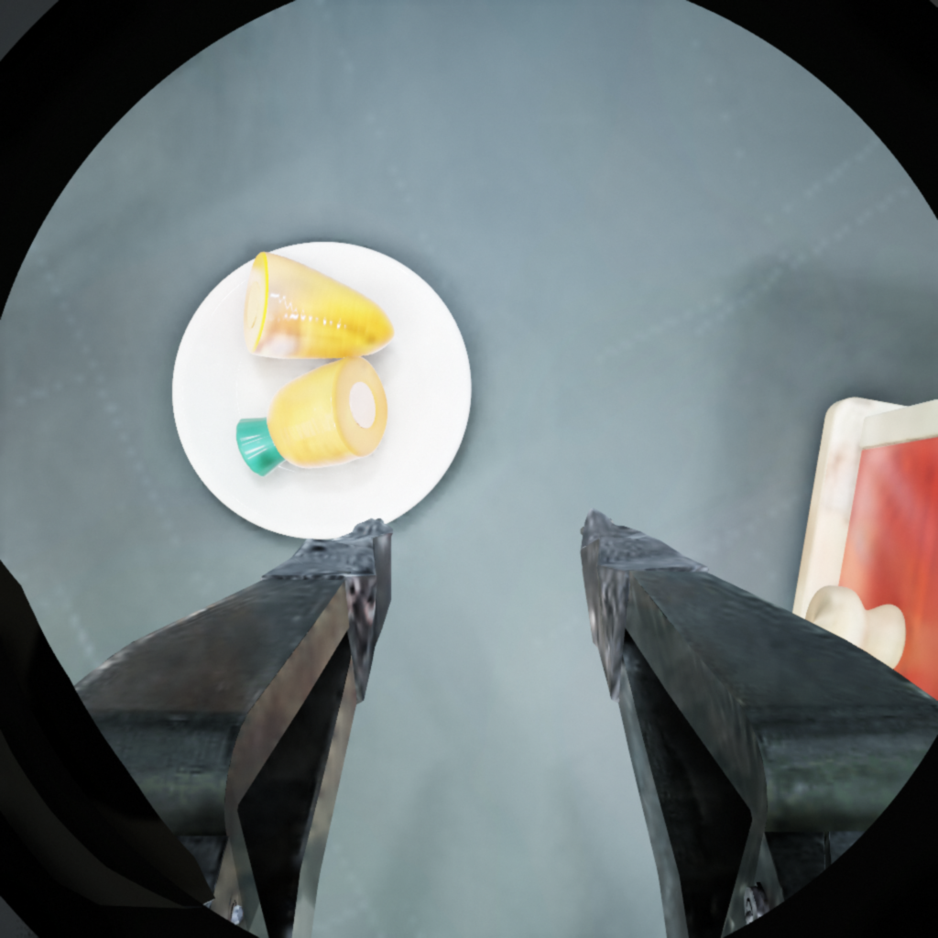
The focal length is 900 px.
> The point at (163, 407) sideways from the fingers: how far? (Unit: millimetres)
I'd say 109 millimetres to the left.
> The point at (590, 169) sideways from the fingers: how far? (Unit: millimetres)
I'd say 40 millimetres to the right.
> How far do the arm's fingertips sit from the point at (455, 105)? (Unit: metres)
0.209 metres in a straight line.
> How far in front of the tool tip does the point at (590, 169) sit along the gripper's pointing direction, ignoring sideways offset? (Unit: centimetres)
That'd be 19.2 centimetres.
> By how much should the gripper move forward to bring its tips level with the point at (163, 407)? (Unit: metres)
About 0.145 metres, forward only.
